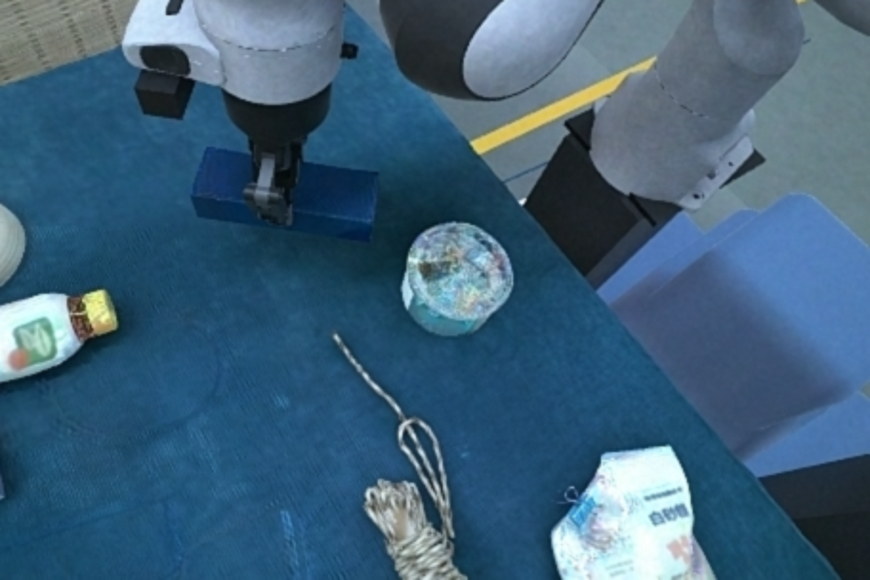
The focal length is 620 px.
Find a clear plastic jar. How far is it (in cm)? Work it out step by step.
Position in the image: (430, 325)
Opposite edges: (402, 295), (474, 331)
Apparent size = √((474 − 402)² + (331 − 295)²) = 80 px
Physical size ≈ 8.0 cm
Depth = focal length × physical size ÷ apparent size = 620 × 8.0 ÷ 80 = 62.0 cm
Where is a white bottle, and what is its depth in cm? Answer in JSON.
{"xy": [14, 355], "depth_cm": 52.5}
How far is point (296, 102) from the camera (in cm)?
39.5
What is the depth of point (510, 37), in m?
0.27
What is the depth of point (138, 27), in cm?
37.3
